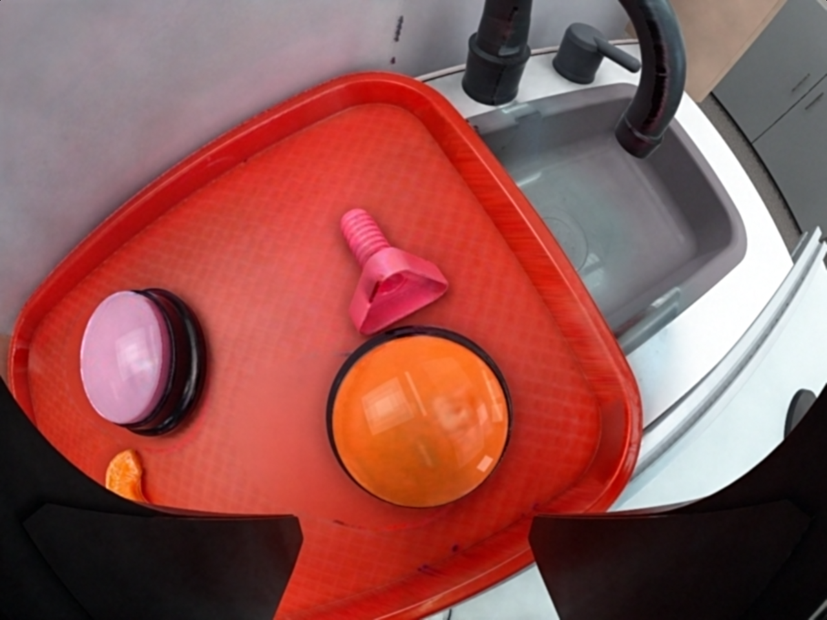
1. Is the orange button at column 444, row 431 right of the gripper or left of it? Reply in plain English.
right
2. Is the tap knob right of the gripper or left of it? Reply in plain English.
right
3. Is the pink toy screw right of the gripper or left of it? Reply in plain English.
left
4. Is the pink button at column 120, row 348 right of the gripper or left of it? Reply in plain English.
left
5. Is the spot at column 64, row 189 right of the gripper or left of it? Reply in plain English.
left
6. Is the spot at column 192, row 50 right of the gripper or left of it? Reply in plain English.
left
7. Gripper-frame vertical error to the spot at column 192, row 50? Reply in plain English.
It's 19.5 centimeters up in the gripper's frame.
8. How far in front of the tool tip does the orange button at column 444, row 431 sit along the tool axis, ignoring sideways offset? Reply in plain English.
3.5 centimeters ahead.
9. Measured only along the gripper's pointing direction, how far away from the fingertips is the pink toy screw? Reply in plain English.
It's 9.1 centimeters.
